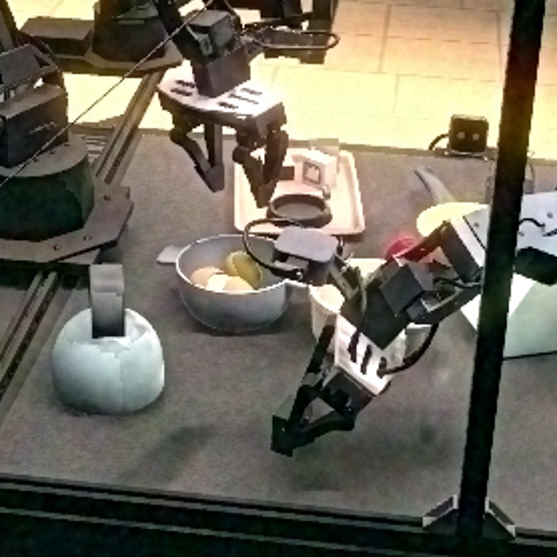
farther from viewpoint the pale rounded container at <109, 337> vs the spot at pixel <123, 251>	The spot at pixel <123, 251>
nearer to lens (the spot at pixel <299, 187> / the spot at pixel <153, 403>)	The spot at pixel <153, 403>
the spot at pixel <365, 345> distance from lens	1.2m
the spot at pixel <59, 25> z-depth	2.0m
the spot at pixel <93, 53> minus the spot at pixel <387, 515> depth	0.8m
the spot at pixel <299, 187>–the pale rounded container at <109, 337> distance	0.5m
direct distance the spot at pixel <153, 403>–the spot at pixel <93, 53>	0.8m
